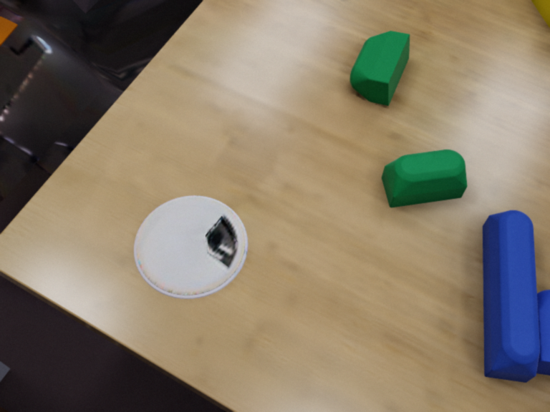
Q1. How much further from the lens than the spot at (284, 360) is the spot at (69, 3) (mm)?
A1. 1215

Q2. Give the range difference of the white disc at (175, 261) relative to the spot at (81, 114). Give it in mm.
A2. -1006

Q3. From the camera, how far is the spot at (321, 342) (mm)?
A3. 495

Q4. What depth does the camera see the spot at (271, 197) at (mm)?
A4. 556

